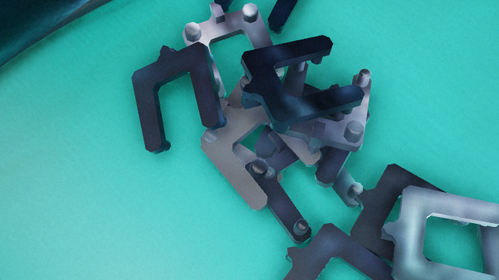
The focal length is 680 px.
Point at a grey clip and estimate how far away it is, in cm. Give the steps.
Pixel: (235, 22)
Edge pixels: (183, 31), (263, 22)
Size in pixels = √((263 - 183)² + (31 - 22)²) = 81 px
Real size ≈ 2.3 cm
Distance = focal length · real size / size in pixels = 680 · 2.3 / 81 = 19.3 cm
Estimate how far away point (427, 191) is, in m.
0.159
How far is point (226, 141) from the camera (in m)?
0.171
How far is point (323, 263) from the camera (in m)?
0.159
